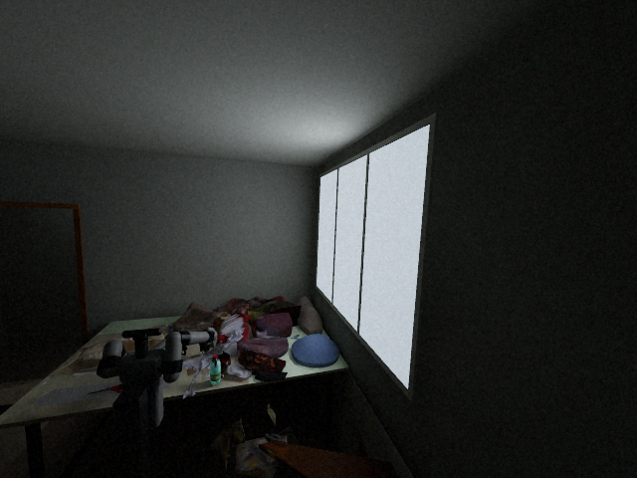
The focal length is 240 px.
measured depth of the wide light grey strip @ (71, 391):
1.58 m
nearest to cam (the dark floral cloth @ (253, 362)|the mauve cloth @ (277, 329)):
the dark floral cloth
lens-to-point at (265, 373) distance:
1.78 m
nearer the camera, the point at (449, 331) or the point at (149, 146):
the point at (449, 331)
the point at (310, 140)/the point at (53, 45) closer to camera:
the point at (53, 45)
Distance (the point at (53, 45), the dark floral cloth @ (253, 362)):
1.97 m
